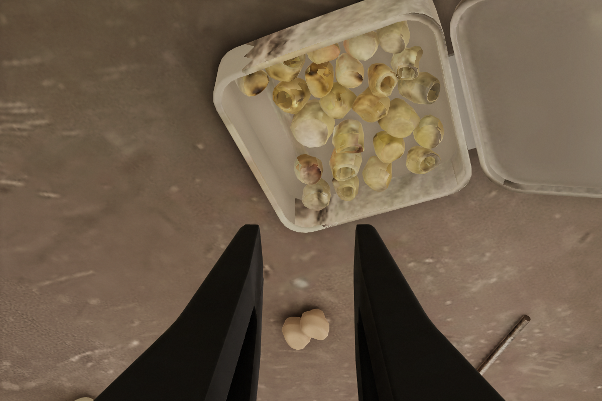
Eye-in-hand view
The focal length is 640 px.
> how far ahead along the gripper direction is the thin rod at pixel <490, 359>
6.5 centimeters more.
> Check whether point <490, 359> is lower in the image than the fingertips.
Yes.
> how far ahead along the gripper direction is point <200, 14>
6.7 centimeters more.
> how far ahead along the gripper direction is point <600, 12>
4.2 centimeters more.
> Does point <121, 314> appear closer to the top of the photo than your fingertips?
No.
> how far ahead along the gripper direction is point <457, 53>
5.2 centimeters more.
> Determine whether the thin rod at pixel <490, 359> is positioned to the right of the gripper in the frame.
yes
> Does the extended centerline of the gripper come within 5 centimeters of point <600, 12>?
no
